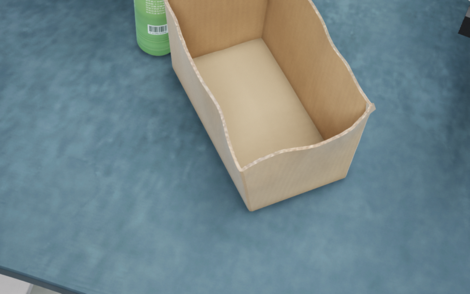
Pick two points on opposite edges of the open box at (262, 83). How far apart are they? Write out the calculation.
Actual span ≈ 18.2 cm
Opposite edges: (199, 118), (335, 45)
Span in pixels = √((335 - 199)² + (118 - 45)²) = 154 px
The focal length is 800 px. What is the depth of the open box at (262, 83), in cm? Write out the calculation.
Distance from the camera = focal length × actual span / span in pixels = 800 × 18.2 / 154 = 94.5 cm
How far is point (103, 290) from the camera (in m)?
0.869
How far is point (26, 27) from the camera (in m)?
1.030
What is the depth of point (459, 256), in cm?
90.8
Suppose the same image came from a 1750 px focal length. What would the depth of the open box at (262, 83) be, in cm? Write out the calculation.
Distance from the camera = focal length × actual span / span in pixels = 1750 × 18.2 / 154 = 206.8 cm
